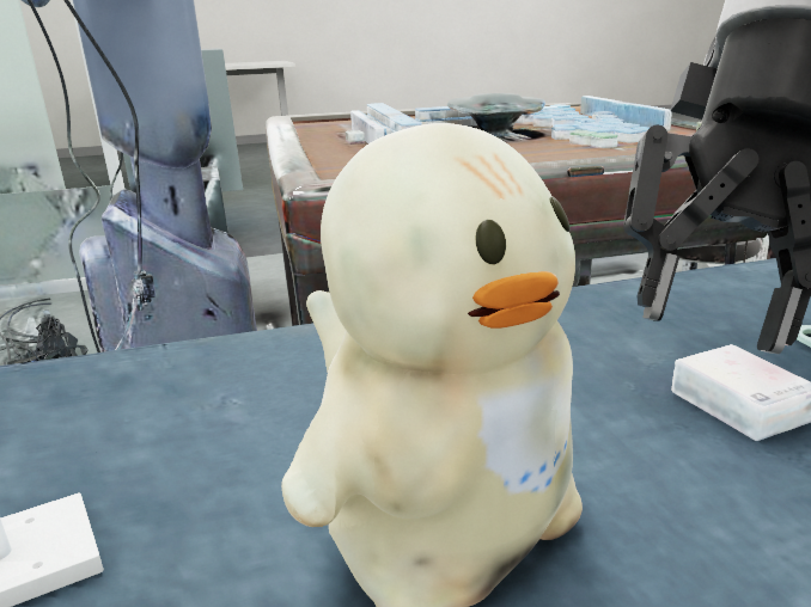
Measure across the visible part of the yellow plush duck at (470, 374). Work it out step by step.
Real size ≈ 9.7 cm
Edge pixels: (326, 379), (572, 372)
Size in the image = √((572 - 326)² + (379 - 372)²) = 246 px
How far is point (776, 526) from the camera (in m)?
0.349
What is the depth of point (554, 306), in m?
0.249
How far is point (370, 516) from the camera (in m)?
0.284
